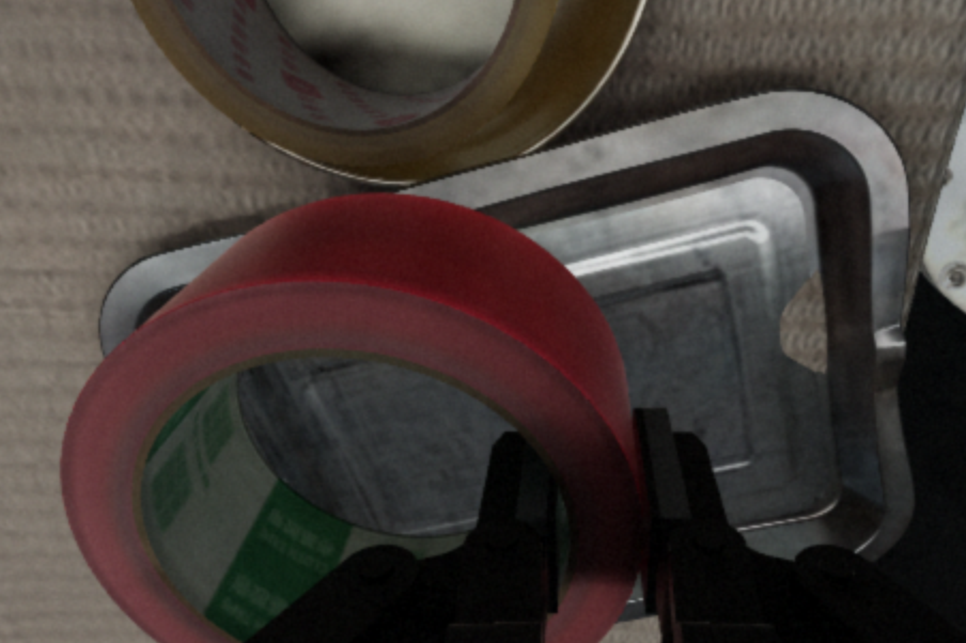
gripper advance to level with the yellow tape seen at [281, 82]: 0.068 m
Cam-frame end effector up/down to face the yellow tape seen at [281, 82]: up
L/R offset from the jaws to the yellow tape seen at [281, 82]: 0.076 m left
